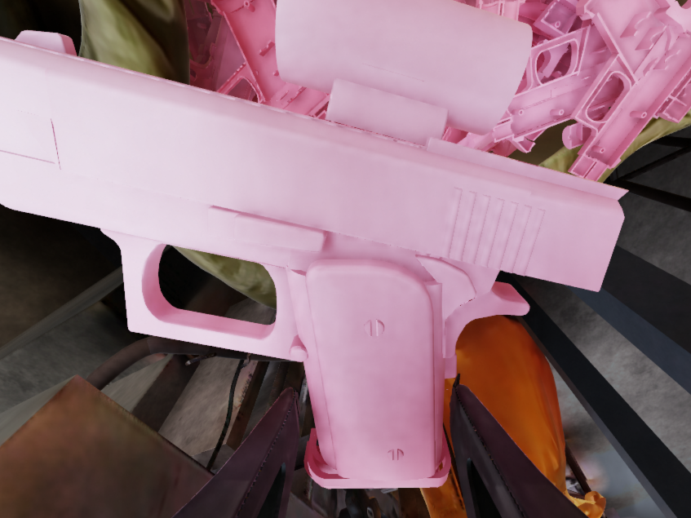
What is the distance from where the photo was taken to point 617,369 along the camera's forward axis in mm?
1198

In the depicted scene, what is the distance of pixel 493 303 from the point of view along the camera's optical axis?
0.071 metres

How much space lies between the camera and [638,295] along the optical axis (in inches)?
10.14

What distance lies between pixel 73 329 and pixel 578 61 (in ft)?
2.006

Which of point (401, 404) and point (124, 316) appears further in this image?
point (124, 316)

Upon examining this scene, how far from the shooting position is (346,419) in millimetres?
79

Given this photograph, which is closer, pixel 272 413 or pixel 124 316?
pixel 272 413

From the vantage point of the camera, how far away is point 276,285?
0.255 ft

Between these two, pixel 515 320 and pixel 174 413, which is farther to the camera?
pixel 515 320

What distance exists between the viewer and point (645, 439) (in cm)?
42.2

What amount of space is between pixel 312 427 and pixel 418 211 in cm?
42.5

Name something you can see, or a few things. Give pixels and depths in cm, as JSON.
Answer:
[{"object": "pink toy gun", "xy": [442, 238], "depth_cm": 6.3}]

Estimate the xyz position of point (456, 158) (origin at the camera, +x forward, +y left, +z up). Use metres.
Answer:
(0.060, -0.023, 0.020)

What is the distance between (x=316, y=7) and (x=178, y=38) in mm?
223

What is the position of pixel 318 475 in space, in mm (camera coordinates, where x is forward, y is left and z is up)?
(92, 8, -66)

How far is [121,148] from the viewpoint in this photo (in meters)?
0.060

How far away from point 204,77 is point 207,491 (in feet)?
1.129

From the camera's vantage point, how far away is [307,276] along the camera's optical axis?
0.064m
